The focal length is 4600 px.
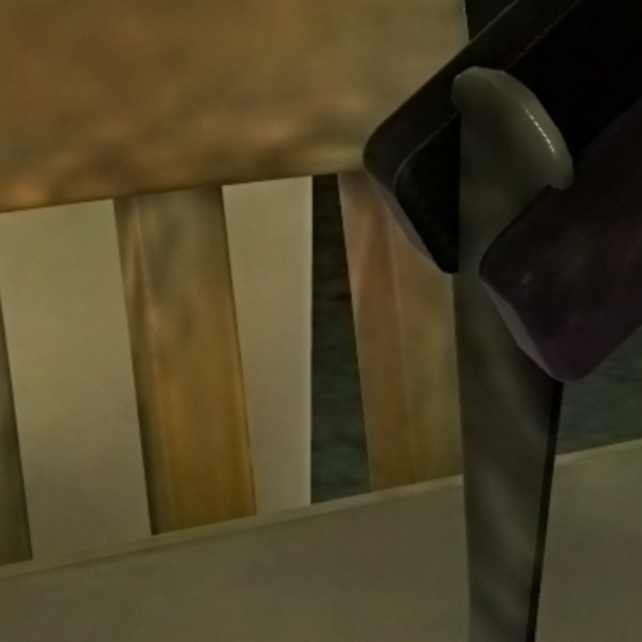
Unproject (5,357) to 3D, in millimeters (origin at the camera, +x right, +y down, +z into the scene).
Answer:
(-80, 9, 1168)

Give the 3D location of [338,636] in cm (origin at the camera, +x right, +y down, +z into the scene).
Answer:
(0.4, 7.0, 102.5)

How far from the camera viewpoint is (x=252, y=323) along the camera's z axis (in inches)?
80.44

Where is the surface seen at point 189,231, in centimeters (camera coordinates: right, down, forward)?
(-3.4, -2.3, 118.2)

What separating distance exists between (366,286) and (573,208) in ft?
2.456

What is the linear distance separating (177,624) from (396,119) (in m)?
0.566

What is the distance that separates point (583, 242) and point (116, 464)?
1584 mm

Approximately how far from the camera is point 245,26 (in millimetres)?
1175

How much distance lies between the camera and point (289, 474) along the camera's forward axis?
6.819 ft

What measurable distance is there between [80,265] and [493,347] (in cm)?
151.3

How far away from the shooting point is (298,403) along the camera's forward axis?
2.068 m

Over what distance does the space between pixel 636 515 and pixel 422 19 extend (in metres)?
0.169

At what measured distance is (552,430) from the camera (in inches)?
19.21

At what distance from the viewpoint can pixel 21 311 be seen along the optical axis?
1.991 metres

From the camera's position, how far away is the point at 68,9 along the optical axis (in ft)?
3.799

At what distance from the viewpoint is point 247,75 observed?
117.7 centimetres

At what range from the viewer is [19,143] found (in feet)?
3.793

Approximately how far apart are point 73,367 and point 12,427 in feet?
2.762
